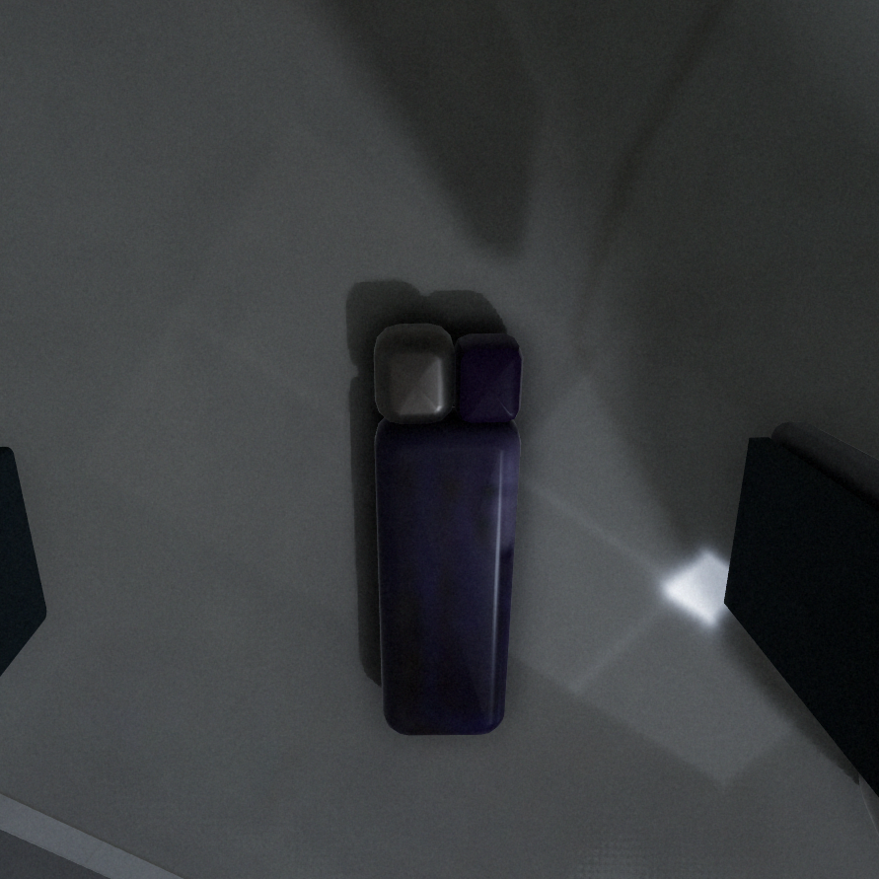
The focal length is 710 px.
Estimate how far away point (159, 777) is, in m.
0.155
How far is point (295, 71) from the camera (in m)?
0.100
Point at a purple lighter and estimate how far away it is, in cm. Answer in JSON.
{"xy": [451, 486], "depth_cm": 11.4}
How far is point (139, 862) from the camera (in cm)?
129.0
